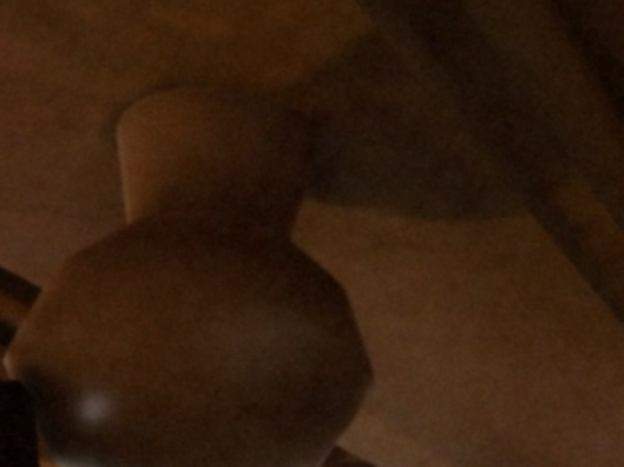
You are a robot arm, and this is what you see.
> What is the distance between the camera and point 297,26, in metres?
Roughly 0.075 metres
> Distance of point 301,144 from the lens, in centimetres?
Roughly 8.5 centimetres
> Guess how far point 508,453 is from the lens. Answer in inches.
Roughly 6.3 inches
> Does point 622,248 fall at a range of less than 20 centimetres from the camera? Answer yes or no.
Yes
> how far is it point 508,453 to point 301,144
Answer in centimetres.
Roughly 9.1 centimetres
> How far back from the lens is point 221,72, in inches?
Roughly 3.1 inches
